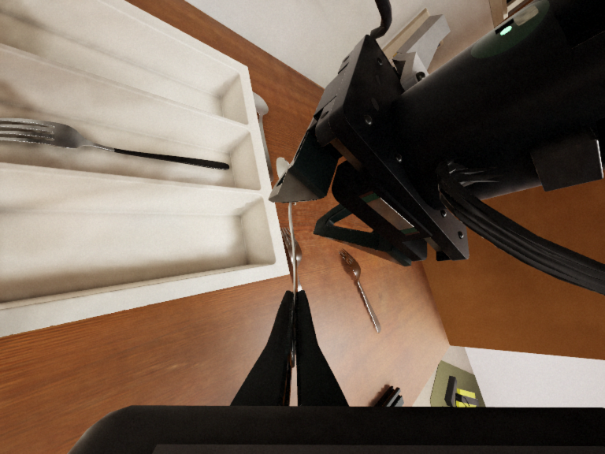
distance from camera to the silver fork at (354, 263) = 436 millimetres
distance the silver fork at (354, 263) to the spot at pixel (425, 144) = 378 millimetres
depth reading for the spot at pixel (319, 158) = 98 millimetres
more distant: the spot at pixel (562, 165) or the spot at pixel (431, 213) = The spot at pixel (431, 213)
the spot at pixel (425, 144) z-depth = 77 millimetres
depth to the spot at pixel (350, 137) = 70 millimetres
